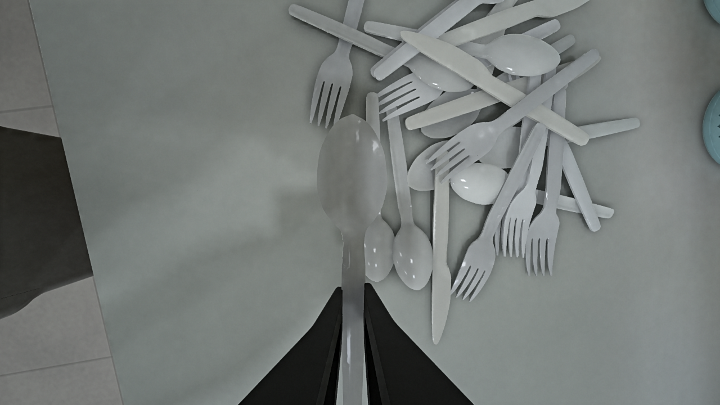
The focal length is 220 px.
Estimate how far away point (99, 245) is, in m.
0.170
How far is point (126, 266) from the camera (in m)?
0.172
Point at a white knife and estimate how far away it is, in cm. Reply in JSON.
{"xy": [438, 289], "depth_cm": 18.2}
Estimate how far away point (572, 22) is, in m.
0.179
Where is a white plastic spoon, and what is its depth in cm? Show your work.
Location: (515, 54)
Endpoints: (505, 72), (510, 34)
Size in the image = √((510 - 505)² + (72 - 34)²) = 38 px
Real size ≈ 2.9 cm
Depth = focal length · real size / size in the image = 220 · 2.9 / 38 = 16.8 cm
